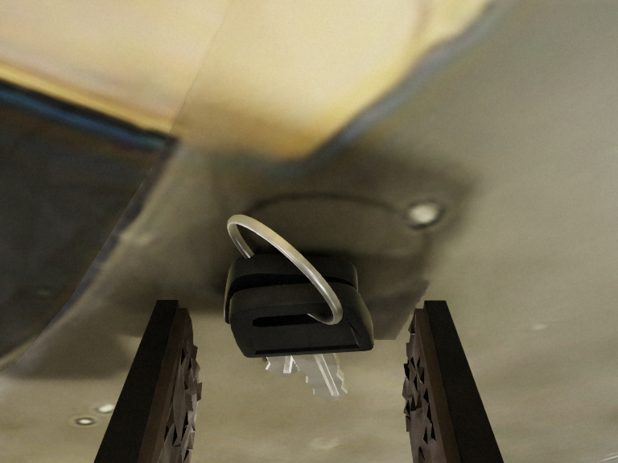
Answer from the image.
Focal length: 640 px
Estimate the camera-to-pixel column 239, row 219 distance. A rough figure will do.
approx. 10 cm
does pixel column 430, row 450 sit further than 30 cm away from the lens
nope
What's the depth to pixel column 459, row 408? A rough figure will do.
approx. 10 cm
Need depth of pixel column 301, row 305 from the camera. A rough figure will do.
approx. 11 cm
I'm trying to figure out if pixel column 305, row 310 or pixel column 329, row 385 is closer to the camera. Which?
pixel column 305, row 310
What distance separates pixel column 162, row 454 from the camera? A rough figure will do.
approx. 10 cm
